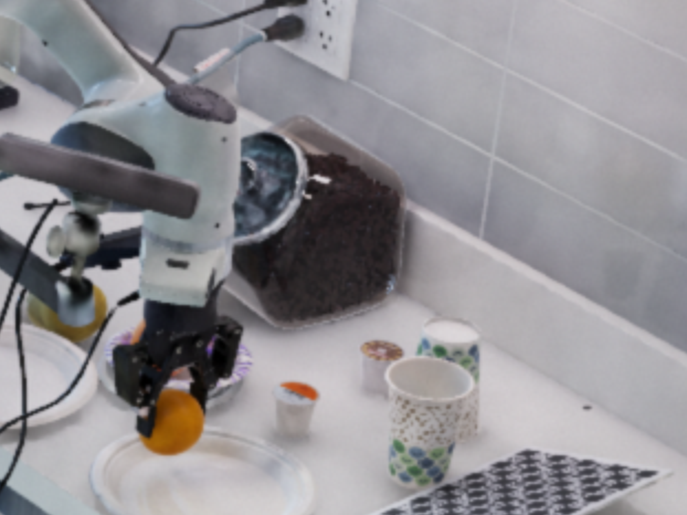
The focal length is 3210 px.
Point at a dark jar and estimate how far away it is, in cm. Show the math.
Position in the image: (336, 206)
Edge pixels: (297, 329), (348, 139)
Apparent span = sqrt((348 - 297)^2 + (329 - 139)^2) = 197 px
Actual span: about 21.2 cm
Distance = focal length * actual span / apparent span = 3210 * 21.2 / 197 = 345.4 cm
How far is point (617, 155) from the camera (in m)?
3.321
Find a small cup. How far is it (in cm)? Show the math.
Position in the image: (288, 403)
Edge pixels: (296, 382), (296, 437)
Apparent span = 437 - 382 = 55 px
Actual span: about 5.7 cm
Distance = focal length * actual span / apparent span = 3210 * 5.7 / 55 = 332.7 cm
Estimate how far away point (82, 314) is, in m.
2.648
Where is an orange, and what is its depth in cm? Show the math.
Position in the image: (186, 416)
Edge pixels: (160, 454), (189, 396)
Apparent span = sqrt((189 - 160)^2 + (454 - 396)^2) = 65 px
Actual span: about 6.4 cm
Distance = focal length * actual span / apparent span = 3210 * 6.4 / 65 = 316.1 cm
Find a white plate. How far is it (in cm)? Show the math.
Position in the image: (151, 498)
Edge pixels: (91, 484), (317, 484)
Apparent span = 317 - 91 = 226 px
Actual span: about 22.3 cm
Distance = focal length * actual span / apparent span = 3210 * 22.3 / 226 = 316.7 cm
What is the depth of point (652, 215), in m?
3.309
